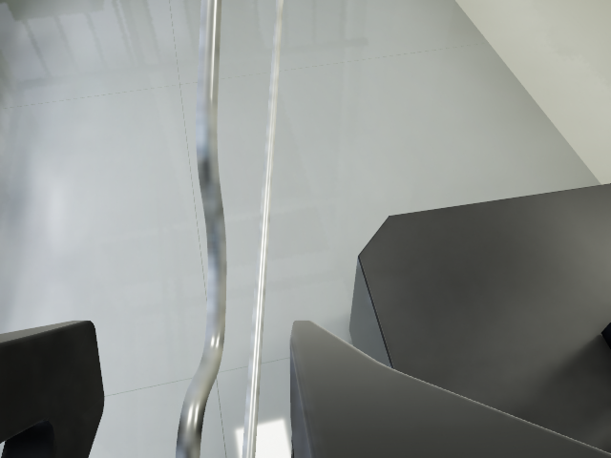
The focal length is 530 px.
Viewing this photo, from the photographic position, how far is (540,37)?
4.897 ft

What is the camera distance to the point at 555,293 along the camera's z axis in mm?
686

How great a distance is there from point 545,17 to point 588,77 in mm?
296

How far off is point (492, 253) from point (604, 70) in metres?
0.962

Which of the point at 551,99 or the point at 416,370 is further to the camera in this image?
the point at 551,99

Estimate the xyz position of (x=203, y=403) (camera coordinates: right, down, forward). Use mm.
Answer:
(-12, 20, 61)

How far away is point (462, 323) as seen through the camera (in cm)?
65.9

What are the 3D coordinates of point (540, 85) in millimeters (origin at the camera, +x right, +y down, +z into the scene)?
(598, -365, 1354)

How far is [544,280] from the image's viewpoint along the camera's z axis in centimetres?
69.9

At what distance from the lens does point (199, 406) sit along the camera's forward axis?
2.37 inches

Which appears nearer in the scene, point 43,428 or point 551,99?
point 43,428

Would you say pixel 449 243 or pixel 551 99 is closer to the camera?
pixel 449 243

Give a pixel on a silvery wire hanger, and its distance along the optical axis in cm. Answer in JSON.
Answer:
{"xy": [208, 66], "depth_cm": 6.6}

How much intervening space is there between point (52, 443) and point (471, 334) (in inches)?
25.21

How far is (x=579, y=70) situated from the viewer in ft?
4.576

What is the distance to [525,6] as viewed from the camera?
5.252ft

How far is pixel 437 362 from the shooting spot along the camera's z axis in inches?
24.71

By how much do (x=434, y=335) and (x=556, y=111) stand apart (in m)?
0.885
